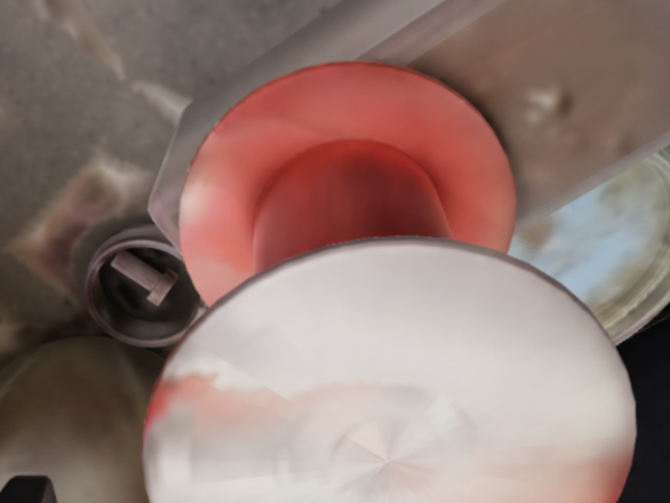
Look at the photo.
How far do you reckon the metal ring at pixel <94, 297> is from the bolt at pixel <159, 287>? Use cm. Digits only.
1.9

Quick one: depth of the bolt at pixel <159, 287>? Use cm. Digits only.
29.3

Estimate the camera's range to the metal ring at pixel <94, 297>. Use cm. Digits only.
29.4

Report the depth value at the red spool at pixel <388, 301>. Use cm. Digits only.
10.9

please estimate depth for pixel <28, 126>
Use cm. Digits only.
28.2

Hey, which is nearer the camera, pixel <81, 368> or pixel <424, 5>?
pixel <424, 5>

